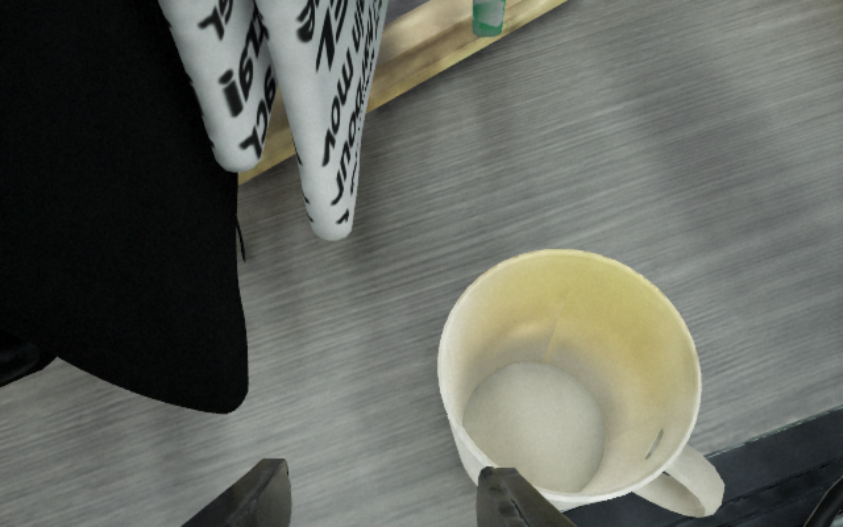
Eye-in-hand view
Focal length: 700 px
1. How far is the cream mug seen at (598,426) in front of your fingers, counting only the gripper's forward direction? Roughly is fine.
0.12 metres along the approach axis.
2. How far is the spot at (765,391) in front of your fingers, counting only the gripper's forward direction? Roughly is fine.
0.14 metres along the approach axis.
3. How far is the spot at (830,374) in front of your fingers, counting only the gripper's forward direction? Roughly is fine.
0.14 metres along the approach axis.
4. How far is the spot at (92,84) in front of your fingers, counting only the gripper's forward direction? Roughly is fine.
0.05 metres along the approach axis.
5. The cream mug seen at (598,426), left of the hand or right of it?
Looks like right.
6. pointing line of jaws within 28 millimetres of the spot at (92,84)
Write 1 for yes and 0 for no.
0
